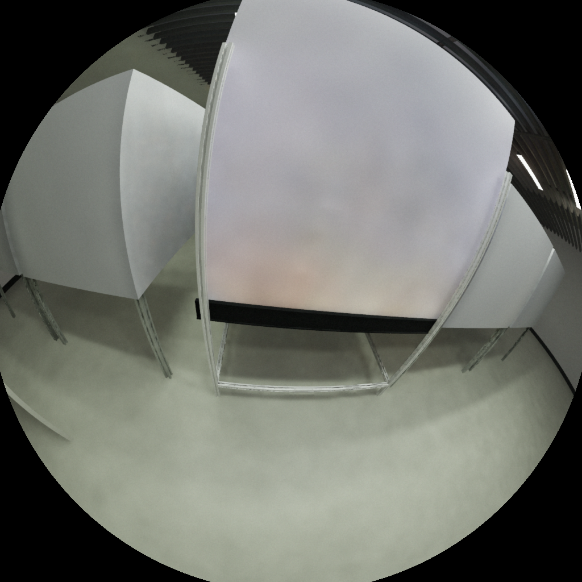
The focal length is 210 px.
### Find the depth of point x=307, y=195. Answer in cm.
57.4

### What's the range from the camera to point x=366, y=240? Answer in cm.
67.2

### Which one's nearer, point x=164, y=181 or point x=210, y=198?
point x=210, y=198

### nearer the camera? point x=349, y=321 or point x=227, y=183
point x=227, y=183

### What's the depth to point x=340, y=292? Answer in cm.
79.9

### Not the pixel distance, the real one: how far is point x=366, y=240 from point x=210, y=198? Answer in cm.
53.1

